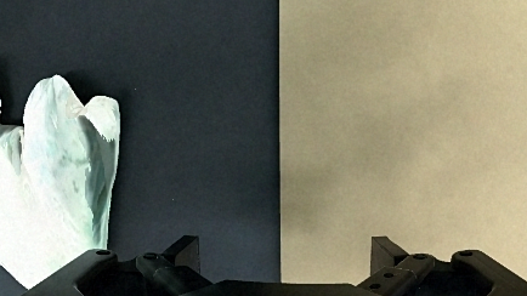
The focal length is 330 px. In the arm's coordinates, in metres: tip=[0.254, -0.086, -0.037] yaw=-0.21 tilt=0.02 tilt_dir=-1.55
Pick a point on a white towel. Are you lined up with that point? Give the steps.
White towel: pixel (34, 200)
Going straight down, the gripper lands at: (285, 235)
Error right in the picture ≈ -0.178 m
Error up in the picture ≈ 0.012 m
Picture right, in the arm's axes = (cos(yaw), sin(yaw)) = (cos(-0.21), sin(-0.21)) = (0.978, -0.208)
Picture up, in the arm's axes = (-sin(yaw), cos(yaw)) = (0.208, 0.978)
Move = error right * picture right + error up * picture up = -0.178 * (0.978, -0.208) + 0.012 * (0.208, 0.978) = (-0.172, 0.049) m
New position = tip + move = (0.254, -0.086) + (-0.172, 0.049) = (0.082, -0.037) m
Length of the move = sqrt((-0.172)^2 + 0.049^2) = 0.179 m
Lined up (within 0.02 m)? 0.179 >= 0.02, so no
